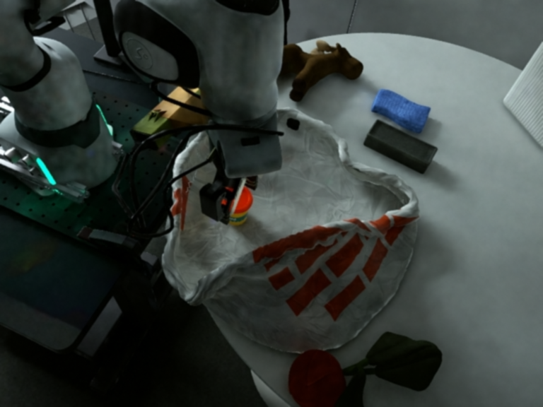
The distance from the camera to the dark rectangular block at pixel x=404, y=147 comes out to 80 cm.
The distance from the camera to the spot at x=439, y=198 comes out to 78 cm.
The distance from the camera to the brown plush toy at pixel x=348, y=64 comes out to 91 cm.
